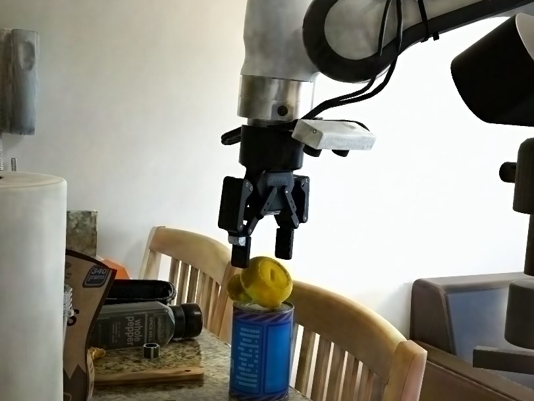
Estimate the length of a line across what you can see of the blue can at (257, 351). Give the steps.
Physical size ≈ 7.3 cm
Edge pixels: (231, 350), (290, 353)
Size in pixels = √((290 − 231)² + (353 − 350)²) = 59 px
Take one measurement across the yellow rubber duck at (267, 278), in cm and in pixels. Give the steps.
Physical size ≈ 6.7 cm
Edge pixels: (243, 303), (282, 264)
Size in pixels = √((282 − 243)² + (303 − 264)²) = 55 px
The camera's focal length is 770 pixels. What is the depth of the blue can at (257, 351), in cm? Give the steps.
Depth = focal length × physical size / size in pixels = 770 × 7.3 / 59 = 95.3 cm
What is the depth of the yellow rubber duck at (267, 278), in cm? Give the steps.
Depth = focal length × physical size / size in pixels = 770 × 6.7 / 55 = 93.8 cm
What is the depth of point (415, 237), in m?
2.249
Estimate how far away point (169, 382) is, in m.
0.973
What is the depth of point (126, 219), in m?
1.789
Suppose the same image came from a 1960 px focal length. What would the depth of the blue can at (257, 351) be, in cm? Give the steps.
Depth = focal length × physical size / size in pixels = 1960 × 7.3 / 59 = 242.5 cm
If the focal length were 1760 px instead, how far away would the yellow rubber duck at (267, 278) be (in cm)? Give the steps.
Depth = focal length × physical size / size in pixels = 1760 × 6.7 / 55 = 214.4 cm
